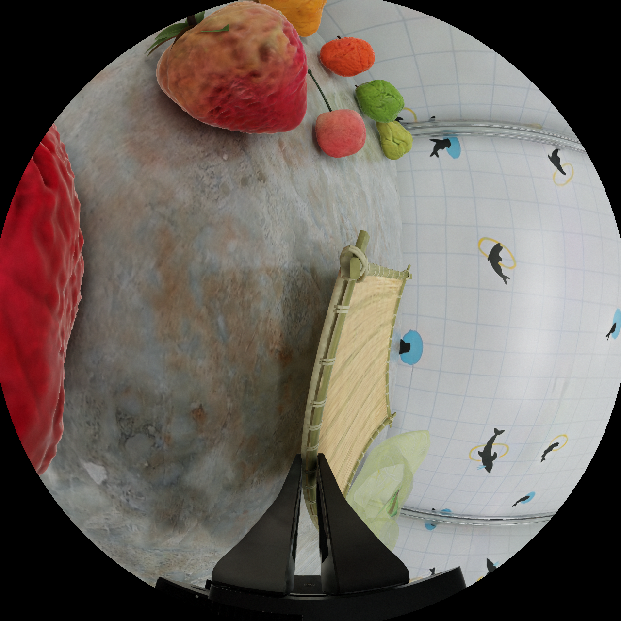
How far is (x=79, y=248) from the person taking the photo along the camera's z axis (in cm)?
2.4

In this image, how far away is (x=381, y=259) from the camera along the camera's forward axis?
0.983 feet

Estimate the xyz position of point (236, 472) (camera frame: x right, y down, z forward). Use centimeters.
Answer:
(-4.2, 9.3, 9.6)

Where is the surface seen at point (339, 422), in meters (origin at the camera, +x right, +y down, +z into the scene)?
(0.020, 0.077, 0.136)

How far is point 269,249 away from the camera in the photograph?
112 mm

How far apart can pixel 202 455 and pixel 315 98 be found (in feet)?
0.897

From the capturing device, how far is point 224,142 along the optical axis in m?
0.077

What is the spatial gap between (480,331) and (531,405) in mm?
278

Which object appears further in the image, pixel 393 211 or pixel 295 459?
pixel 393 211

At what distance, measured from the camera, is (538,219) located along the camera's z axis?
10.91 inches

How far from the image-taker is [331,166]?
163 mm

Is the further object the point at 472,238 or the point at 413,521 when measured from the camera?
the point at 413,521

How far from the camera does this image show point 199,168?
2.78 inches

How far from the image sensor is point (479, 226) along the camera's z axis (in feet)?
1.226

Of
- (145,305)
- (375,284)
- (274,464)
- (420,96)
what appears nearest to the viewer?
(145,305)

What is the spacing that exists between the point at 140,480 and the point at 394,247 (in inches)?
17.19

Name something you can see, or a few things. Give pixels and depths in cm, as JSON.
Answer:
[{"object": "small pinkish-red fruit", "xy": [341, 136], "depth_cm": 12.2}, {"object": "green fruit", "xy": [380, 99], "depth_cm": 19.2}, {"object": "yellow-green pear", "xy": [398, 138], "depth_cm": 28.3}, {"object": "woven tan tray", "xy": [343, 362], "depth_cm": 11.9}, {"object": "red-orange fruit", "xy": [338, 65], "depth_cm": 13.0}]

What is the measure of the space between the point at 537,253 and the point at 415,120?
0.436 metres
